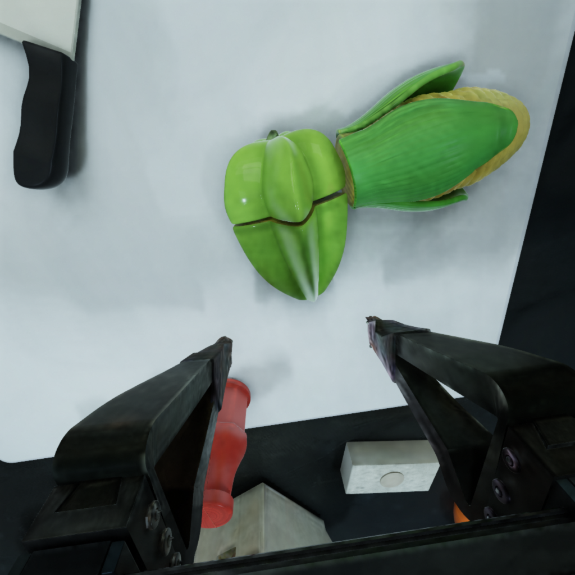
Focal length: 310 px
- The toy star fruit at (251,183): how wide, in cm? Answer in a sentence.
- Side to side, the width of the toy star fruit at (251,183) is about 4.8 cm.
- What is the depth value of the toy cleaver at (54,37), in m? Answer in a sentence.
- The z-distance from the camera to the toy cleaver at (54,37) is 0.113 m.
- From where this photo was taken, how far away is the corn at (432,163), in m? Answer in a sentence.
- The estimated depth of the corn at (432,163) from the camera is 0.109 m.
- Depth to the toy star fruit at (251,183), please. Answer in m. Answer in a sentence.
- Relative to the camera, the toy star fruit at (251,183) sits at a depth of 0.115 m.
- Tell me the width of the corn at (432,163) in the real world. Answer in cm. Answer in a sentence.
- A grasp on the corn at (432,163) requires a jaw opening of about 3.4 cm.
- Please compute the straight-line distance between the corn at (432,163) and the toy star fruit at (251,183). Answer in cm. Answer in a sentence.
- The actual distance between the corn at (432,163) and the toy star fruit at (251,183) is close to 6.6 cm.
